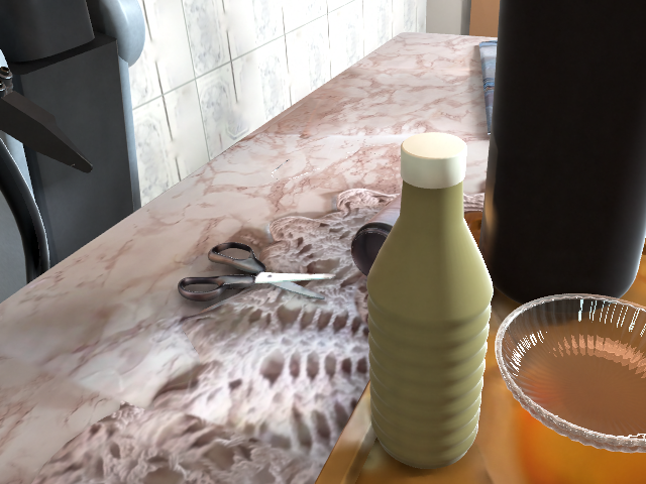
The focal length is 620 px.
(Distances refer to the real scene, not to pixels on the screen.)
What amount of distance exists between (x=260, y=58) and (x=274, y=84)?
0.115 m

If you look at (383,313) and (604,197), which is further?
(604,197)

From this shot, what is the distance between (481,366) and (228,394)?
0.172m

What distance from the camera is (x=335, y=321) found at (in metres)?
0.458

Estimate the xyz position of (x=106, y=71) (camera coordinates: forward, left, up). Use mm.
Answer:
(785, 276, 218)

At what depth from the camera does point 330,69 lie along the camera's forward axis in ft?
7.675

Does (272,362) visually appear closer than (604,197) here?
No

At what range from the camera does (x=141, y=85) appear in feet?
4.912

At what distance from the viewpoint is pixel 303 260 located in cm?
52.7

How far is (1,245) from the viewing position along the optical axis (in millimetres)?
831

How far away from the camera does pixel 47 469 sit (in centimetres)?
36.3

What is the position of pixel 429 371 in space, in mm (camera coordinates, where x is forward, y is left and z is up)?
(294, -51, -62)

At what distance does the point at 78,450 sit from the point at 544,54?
358 millimetres

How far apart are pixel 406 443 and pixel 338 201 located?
326 mm

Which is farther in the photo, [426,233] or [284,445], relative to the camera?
[284,445]

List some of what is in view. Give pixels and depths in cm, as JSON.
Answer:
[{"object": "black handled scissors", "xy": [221, 283], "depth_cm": 49.7}, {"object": "olive green ribbed bottle", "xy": [439, 305], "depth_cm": 27.4}]

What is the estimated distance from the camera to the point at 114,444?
0.373m

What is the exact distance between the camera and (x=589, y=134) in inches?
14.09
